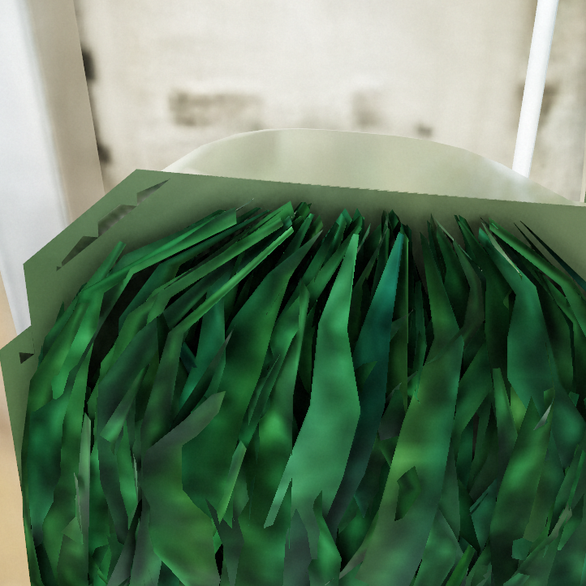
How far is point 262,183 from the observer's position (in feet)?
0.202

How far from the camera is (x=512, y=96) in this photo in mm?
126

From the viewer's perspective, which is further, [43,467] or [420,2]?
[420,2]

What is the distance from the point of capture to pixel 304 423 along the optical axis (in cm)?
6.8

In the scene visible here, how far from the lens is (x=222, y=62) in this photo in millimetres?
125

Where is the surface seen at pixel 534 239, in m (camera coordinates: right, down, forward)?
(0.019, -0.004, 0.064)

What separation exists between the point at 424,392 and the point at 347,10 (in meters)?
0.071

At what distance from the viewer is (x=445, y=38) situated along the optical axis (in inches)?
4.78

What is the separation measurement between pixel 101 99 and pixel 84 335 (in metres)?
0.072

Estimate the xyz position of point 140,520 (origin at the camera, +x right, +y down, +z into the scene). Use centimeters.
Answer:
(-1.4, 2.1, 7.8)

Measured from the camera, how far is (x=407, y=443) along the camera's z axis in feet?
0.232

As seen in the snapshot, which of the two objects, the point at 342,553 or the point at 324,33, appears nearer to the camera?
the point at 342,553

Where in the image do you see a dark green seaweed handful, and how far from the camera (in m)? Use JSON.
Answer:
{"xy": [226, 330], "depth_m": 0.066}

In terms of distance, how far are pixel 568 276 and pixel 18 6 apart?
71 mm

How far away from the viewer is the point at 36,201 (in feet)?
0.374

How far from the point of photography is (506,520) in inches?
3.02

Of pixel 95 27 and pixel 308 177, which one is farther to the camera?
pixel 95 27

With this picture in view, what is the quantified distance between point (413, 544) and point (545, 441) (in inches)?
0.65
